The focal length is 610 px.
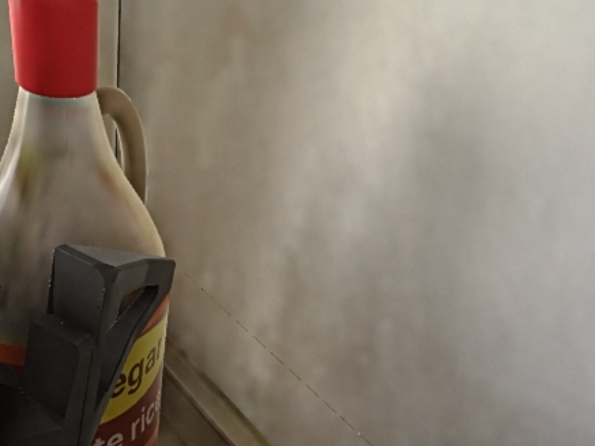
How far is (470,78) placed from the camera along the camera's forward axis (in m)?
0.218

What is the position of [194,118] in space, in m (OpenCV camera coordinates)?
(-0.059, -0.059, 0.340)

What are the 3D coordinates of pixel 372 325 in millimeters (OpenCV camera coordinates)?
(33, 47, 280)

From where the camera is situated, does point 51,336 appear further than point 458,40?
No

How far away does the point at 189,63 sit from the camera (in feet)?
1.083

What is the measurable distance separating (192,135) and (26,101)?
0.146 m

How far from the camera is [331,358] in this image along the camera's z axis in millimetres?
305

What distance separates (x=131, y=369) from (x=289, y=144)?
0.126 m

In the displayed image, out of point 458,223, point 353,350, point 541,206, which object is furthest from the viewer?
point 353,350

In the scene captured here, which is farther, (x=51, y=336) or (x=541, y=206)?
(x=541, y=206)

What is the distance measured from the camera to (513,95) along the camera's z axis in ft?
0.686

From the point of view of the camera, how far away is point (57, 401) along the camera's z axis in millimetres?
170

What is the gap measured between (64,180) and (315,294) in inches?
5.53

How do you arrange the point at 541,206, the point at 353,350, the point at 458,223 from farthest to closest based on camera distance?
the point at 353,350 > the point at 458,223 > the point at 541,206

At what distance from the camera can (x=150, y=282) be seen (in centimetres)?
21.6

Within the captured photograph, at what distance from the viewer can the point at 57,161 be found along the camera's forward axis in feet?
0.679

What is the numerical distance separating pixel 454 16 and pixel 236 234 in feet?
0.551

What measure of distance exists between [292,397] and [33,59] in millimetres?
225

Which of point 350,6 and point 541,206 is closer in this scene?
point 541,206

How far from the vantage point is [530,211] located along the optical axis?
0.705 feet

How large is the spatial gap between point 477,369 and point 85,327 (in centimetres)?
15.4

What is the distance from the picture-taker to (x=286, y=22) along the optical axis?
0.272m

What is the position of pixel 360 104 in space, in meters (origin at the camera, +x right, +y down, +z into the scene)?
(0.025, -0.049, 0.254)
